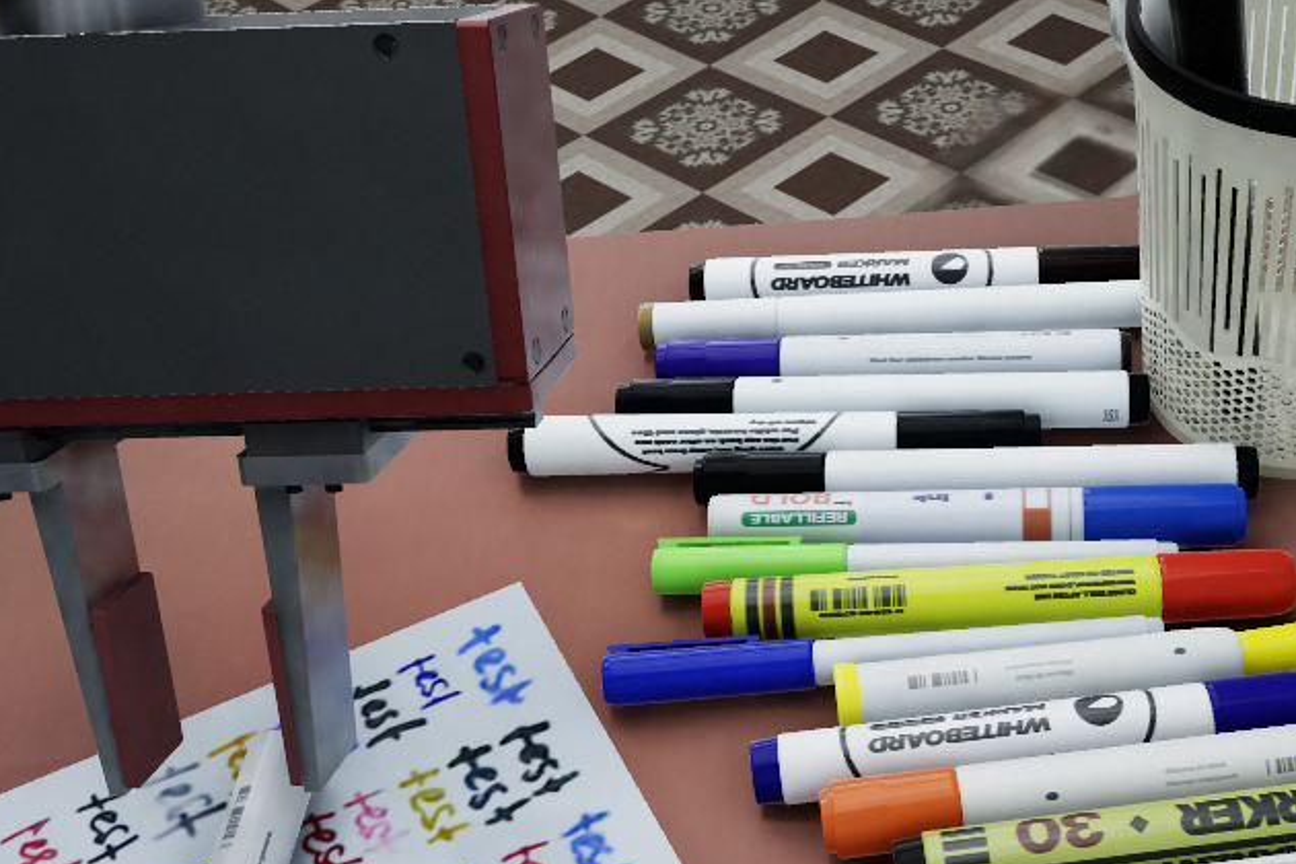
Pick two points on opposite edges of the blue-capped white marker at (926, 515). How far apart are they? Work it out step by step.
Physical size ≈ 13.8 cm
Edge pixels: (708, 515), (1246, 515)
Size in pixels = 1246 − 708 = 538 px
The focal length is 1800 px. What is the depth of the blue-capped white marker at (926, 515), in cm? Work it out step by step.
Depth = focal length × physical size ÷ size in pixels = 1800 × 13.8 ÷ 538 = 46.2 cm
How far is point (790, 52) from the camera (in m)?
2.225
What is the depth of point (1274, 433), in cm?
49.4
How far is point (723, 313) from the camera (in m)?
0.528
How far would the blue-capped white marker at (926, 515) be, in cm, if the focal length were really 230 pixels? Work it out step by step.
Depth = focal length × physical size ÷ size in pixels = 230 × 13.8 ÷ 538 = 5.9 cm
